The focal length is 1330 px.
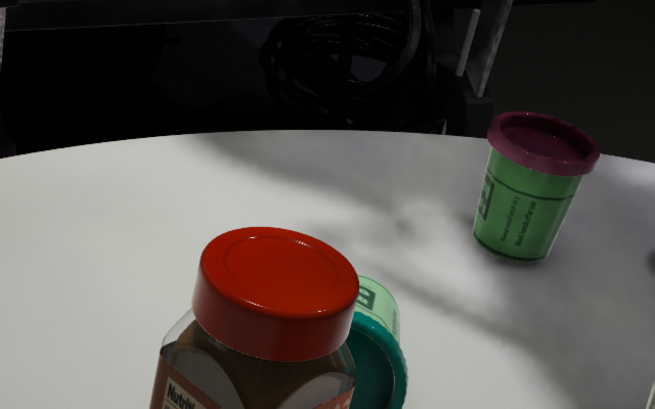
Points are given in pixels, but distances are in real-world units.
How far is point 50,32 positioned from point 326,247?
0.39 metres

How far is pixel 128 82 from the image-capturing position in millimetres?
761

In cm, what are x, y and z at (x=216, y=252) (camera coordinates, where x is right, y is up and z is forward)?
(-3.0, -1.3, 35.6)

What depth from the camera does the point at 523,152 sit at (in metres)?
0.58

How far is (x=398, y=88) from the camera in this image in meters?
0.80

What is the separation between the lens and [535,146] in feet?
1.98

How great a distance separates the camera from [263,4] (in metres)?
0.69

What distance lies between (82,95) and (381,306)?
329 millimetres

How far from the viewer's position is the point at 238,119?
1210mm

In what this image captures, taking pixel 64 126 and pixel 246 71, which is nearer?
pixel 64 126

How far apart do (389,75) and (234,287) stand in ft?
1.38

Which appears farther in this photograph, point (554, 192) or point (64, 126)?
point (64, 126)

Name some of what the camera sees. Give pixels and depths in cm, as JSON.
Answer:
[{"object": "dark curved cable", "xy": [355, 91], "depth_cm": 80.4}]

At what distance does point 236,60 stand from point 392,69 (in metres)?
0.58

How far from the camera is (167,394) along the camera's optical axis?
0.37 m

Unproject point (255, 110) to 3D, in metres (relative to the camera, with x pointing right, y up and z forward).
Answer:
(-0.066, 0.086, 1.220)

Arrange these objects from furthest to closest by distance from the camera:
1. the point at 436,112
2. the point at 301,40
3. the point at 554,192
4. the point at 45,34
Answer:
the point at 301,40, the point at 436,112, the point at 45,34, the point at 554,192

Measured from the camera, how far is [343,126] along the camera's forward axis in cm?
85.0
